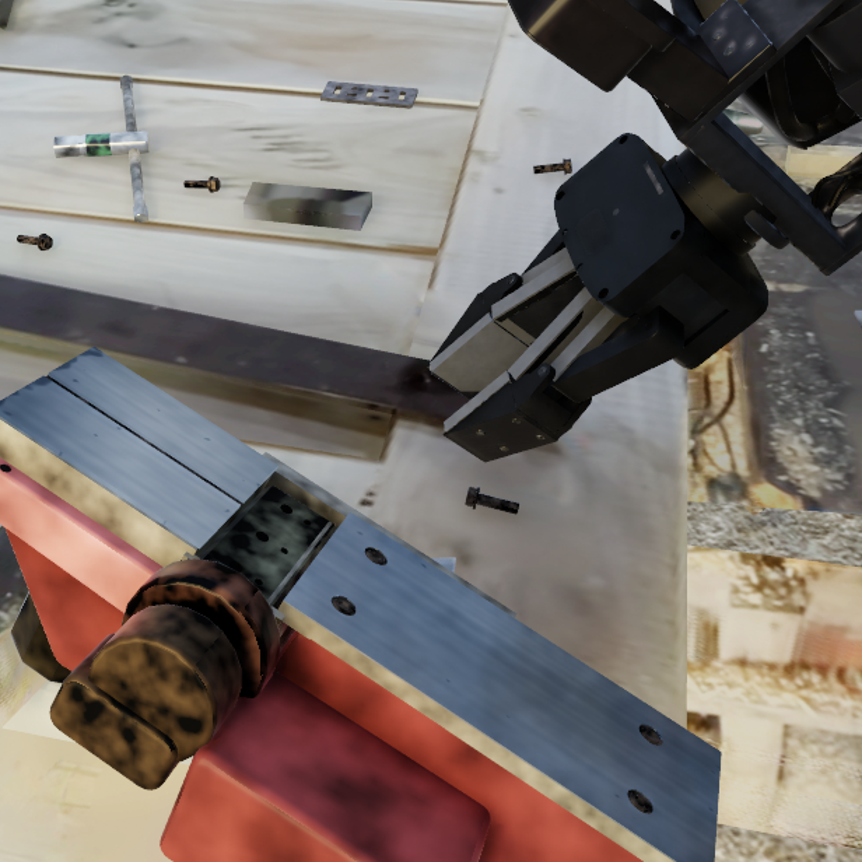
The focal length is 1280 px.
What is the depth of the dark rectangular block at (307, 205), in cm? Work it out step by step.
Real size ≈ 7.9 cm
Endpoints: (245, 199), (369, 212)
Apparent size = √((369 - 245)² + (212 - 199)²) = 125 px
Depth = focal length × real size / apparent size = 1280 × 7.9 / 125 = 80.9 cm
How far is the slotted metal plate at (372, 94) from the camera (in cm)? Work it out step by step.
Real size ≈ 6.8 cm
Endpoints: (323, 91), (415, 98)
Apparent size = √((415 - 323)² + (98 - 91)²) = 92 px
Depth = focal length × real size / apparent size = 1280 × 6.8 / 92 = 94.6 cm
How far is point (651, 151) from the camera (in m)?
0.503
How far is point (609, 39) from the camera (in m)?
0.426
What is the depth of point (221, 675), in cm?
37.2
